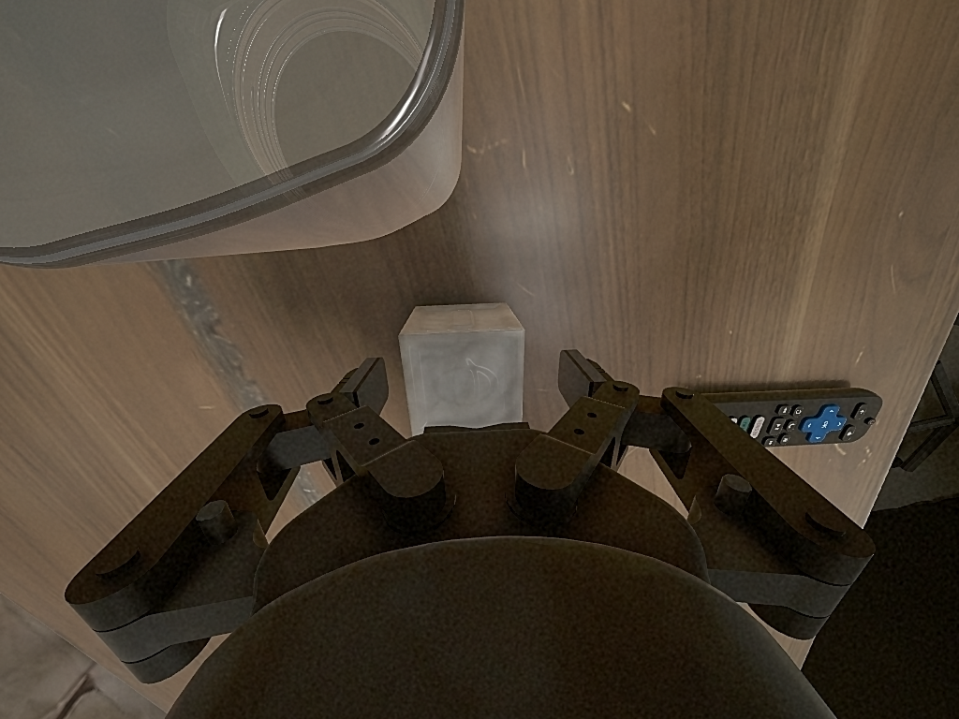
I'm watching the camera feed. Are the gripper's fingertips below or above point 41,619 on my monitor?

The gripper's fingertips appear above point 41,619 in the frame.

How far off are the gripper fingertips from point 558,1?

My estimate: 16.4 cm.

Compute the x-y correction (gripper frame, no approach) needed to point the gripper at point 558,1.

Go 3.9 cm to the right and 15.5 cm up.

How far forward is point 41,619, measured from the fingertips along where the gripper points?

Around 2.6 cm to go.

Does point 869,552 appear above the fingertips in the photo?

No.

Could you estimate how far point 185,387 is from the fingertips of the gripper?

Roughly 18.1 cm.

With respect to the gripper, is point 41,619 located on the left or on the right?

It's left for point 41,619.

